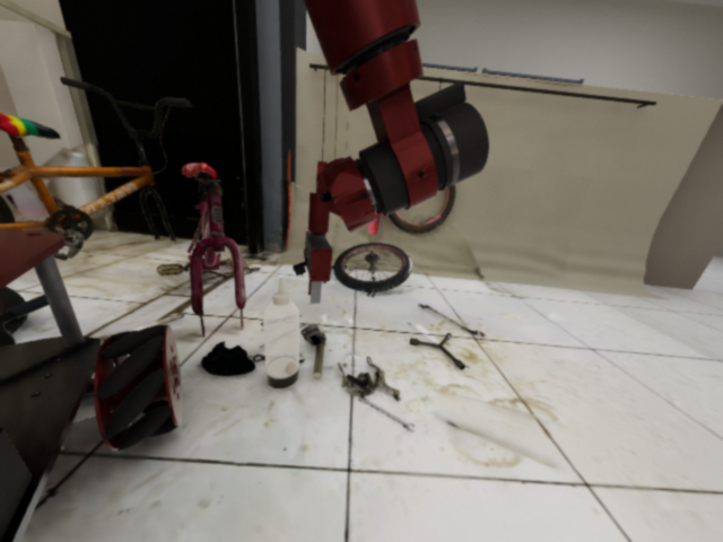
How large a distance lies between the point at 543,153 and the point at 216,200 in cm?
167.4

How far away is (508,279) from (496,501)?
4.171 ft

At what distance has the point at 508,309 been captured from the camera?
3.341 ft

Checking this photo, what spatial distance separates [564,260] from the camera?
1481mm

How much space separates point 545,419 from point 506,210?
4.145 feet

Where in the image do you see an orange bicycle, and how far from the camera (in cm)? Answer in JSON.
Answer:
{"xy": [57, 218], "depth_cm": 89.1}

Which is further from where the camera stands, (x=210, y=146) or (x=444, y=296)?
(x=210, y=146)

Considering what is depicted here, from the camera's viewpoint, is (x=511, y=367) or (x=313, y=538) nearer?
(x=313, y=538)

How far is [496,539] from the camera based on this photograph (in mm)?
326

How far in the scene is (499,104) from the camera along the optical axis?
1.262 metres

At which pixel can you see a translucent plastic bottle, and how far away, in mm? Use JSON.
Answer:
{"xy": [280, 352], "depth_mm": 484}

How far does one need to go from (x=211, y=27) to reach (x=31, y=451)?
1.723 m

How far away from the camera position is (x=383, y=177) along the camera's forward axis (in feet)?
0.657

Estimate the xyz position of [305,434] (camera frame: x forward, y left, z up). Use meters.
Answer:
(0.435, 0.104, -0.303)

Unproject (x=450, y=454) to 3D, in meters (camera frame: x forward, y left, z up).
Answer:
(0.427, -0.162, -0.334)

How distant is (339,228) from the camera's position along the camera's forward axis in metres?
1.474

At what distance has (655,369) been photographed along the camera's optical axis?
72.4 cm

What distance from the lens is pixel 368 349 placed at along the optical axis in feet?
2.225

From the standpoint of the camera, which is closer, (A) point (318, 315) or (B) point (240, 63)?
(A) point (318, 315)
